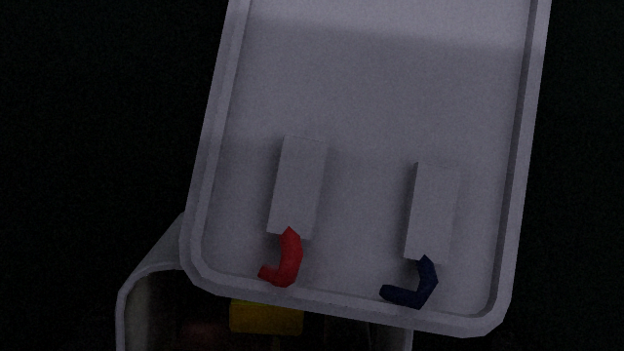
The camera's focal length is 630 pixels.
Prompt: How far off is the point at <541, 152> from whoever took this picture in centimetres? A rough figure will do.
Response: 9 cm

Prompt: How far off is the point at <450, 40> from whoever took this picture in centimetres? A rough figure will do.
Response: 6 cm

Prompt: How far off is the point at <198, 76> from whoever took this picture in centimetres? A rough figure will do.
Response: 9 cm

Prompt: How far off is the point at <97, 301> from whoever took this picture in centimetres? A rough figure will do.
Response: 10 cm

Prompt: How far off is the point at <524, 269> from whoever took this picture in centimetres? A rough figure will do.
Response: 10 cm

